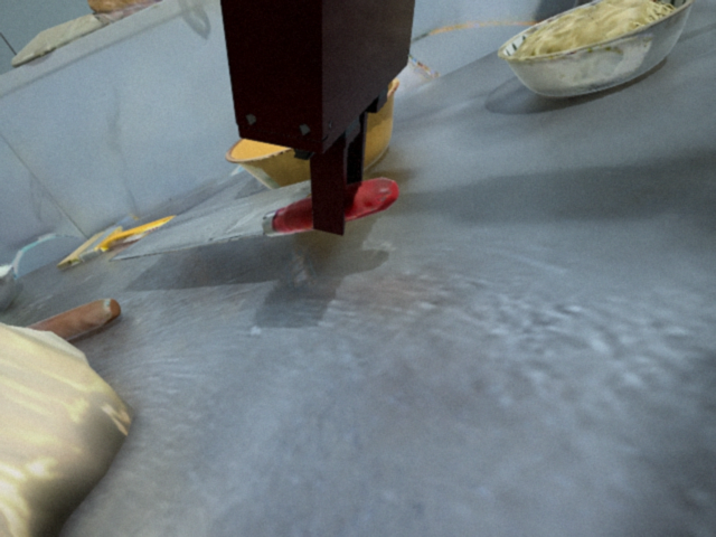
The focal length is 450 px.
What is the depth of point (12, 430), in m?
0.244
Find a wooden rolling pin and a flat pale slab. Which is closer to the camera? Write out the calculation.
Wooden rolling pin: at (90, 318), depth ~ 41.5 cm
Flat pale slab: at (68, 34), depth ~ 59.8 cm
Compare the depths: 41.5 < 59.8
Closer: wooden rolling pin
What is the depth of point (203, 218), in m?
0.460
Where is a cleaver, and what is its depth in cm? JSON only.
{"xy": [282, 209], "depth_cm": 33.4}
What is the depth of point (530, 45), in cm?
47.4
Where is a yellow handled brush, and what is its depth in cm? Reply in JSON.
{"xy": [103, 241], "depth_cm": 64.9}
